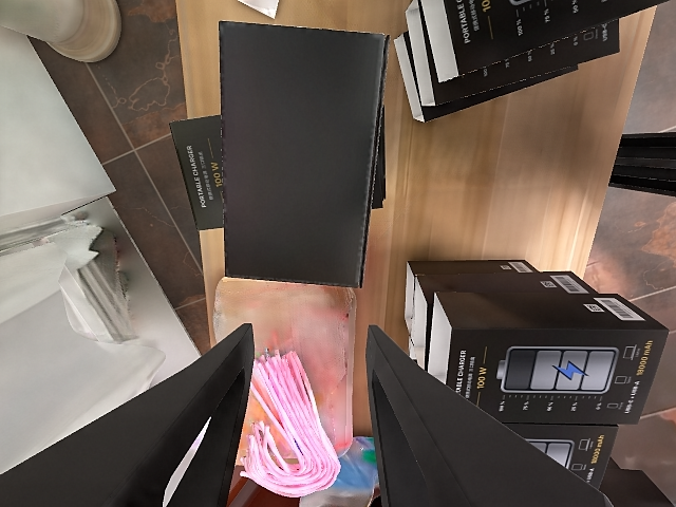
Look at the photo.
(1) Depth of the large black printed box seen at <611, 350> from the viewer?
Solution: Roughly 28.7 cm from the viewpoint.
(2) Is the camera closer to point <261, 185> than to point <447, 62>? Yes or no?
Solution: Yes.
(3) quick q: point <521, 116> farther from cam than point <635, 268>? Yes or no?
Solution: No.
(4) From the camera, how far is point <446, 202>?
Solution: 49.7 cm or so.
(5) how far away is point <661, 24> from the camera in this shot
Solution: I'd say 103.2 cm.
